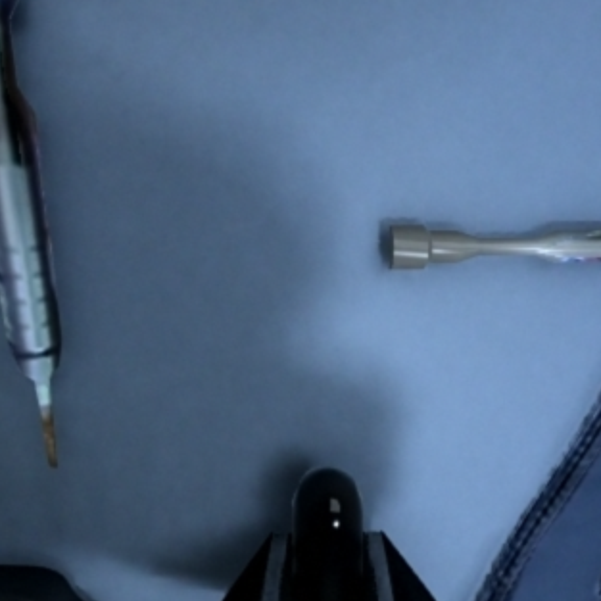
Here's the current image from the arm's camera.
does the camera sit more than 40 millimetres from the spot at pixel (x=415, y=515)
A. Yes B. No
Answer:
A
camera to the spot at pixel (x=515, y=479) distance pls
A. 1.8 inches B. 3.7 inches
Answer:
B
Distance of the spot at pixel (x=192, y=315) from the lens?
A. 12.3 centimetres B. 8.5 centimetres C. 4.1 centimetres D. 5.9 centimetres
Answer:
B
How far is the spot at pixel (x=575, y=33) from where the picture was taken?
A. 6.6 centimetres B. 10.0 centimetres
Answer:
A
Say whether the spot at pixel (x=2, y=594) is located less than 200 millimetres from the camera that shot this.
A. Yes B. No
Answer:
A
